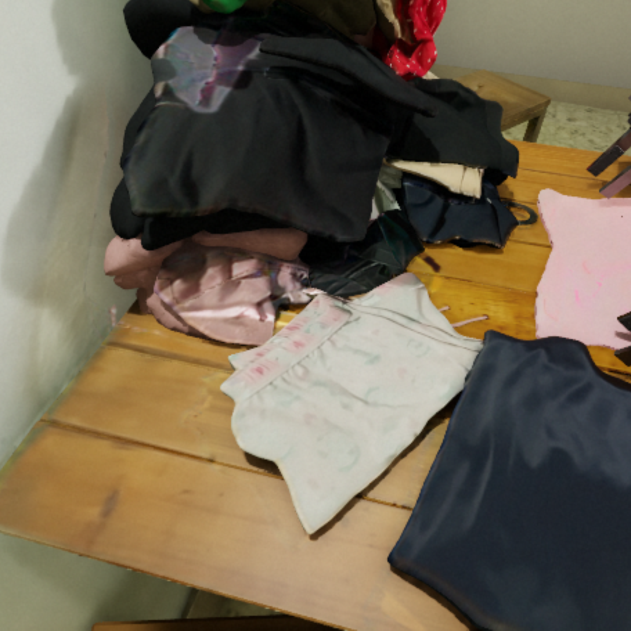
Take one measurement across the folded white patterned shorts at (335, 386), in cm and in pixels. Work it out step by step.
Actual span ≈ 26.1 cm
Opposite edges: (259, 457), (430, 299)
Apparent span = sqrt((430 - 259)^2 + (457 - 299)^2) = 233 px
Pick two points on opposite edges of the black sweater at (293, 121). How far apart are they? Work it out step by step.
Actual span ≈ 32.8 cm
Opposite edges: (138, 128), (437, 115)
Apparent span = sqrt((437 - 138)^2 + (128 - 115)^2) = 299 px
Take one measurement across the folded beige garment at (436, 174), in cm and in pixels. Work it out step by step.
Actual span ≈ 12.8 cm
Opposite edges: (390, 166), (481, 183)
Apparent span = sqrt((481 - 390)^2 + (183 - 166)^2) = 93 px
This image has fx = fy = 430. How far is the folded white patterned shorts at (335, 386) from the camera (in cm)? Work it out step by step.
Depth = focal length * actual span / apparent span = 430 * 26.1 / 233 = 48.2 cm
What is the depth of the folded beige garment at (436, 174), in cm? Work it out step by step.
Depth = focal length * actual span / apparent span = 430 * 12.8 / 93 = 59.2 cm
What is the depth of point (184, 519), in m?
0.38
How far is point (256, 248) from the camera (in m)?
0.50
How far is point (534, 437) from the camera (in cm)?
37.7
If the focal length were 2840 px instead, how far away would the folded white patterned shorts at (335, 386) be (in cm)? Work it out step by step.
Depth = focal length * actual span / apparent span = 2840 * 26.1 / 233 = 318.1 cm
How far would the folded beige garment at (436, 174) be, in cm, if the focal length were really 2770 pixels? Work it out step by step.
Depth = focal length * actual span / apparent span = 2770 * 12.8 / 93 = 381.2 cm
